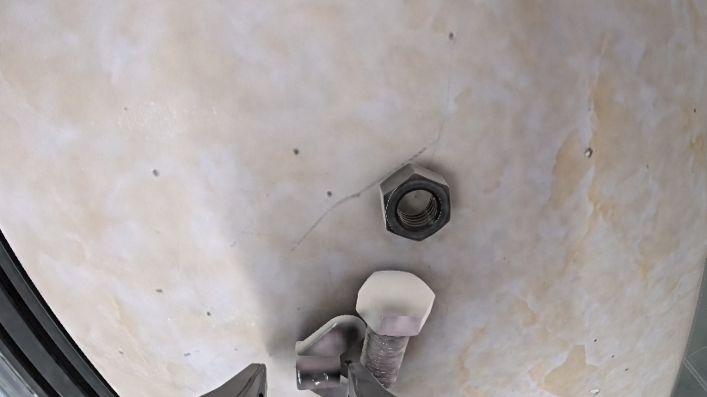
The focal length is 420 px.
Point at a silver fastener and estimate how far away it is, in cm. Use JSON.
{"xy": [325, 381], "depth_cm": 14.7}
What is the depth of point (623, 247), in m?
0.147
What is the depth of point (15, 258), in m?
0.152
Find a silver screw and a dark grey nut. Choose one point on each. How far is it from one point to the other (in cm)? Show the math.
Silver screw: at (402, 297), depth ~ 13.5 cm
Dark grey nut: at (433, 216), depth ~ 13.1 cm
Offset across the image ~ 2.8 cm
Depth offset = 13.5 - 13.1 = 0.4 cm
Straight-line distance = sqrt(offset across the image**2 + depth offset**2) = sqrt(2.8**2 + 0.4**2) = 2.8 cm
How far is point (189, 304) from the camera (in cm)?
15.5
